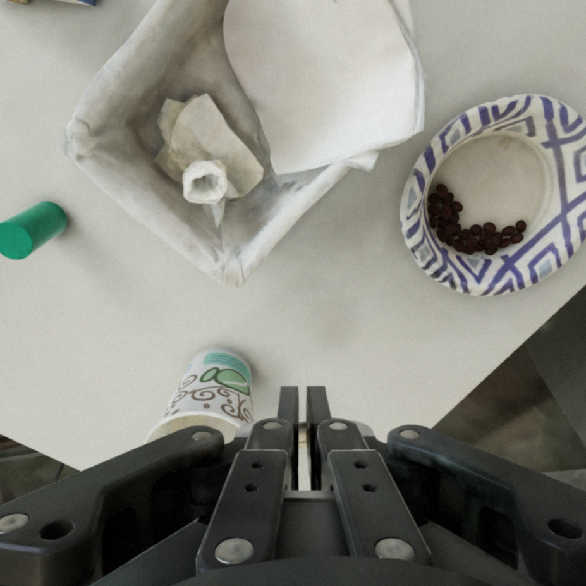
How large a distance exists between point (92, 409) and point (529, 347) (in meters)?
1.203

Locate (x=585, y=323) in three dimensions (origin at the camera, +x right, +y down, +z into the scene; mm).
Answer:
(796, 84, 1282)

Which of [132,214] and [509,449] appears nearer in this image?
[132,214]

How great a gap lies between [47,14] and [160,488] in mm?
353

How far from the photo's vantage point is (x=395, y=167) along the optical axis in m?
0.381

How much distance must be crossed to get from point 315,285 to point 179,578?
353mm

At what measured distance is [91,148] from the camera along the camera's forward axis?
0.293m

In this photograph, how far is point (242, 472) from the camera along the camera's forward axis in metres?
0.097

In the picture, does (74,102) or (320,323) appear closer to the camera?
(74,102)

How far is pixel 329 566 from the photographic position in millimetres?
42

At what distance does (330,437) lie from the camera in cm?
12.3

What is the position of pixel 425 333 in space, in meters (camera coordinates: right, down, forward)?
(0.125, 0.038, 0.445)

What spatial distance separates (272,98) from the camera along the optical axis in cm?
32.9

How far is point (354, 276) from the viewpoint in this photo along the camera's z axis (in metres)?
0.420

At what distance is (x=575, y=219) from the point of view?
1.203ft

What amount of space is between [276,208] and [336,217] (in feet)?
0.214

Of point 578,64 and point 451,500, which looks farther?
point 578,64
